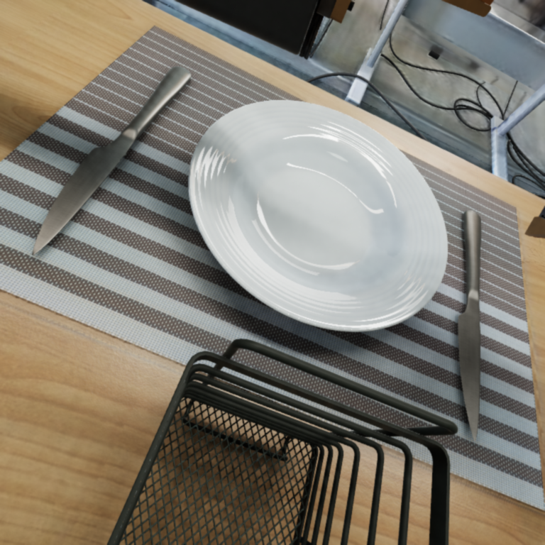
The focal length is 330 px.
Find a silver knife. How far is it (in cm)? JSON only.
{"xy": [81, 185], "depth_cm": 23.7}
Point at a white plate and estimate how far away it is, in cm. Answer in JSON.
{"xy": [330, 226], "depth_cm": 28.4}
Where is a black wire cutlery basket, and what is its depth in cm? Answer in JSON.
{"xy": [441, 512], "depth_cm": 9.2}
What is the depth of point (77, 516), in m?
0.167
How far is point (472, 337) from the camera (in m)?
0.279
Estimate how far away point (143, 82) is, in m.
0.306
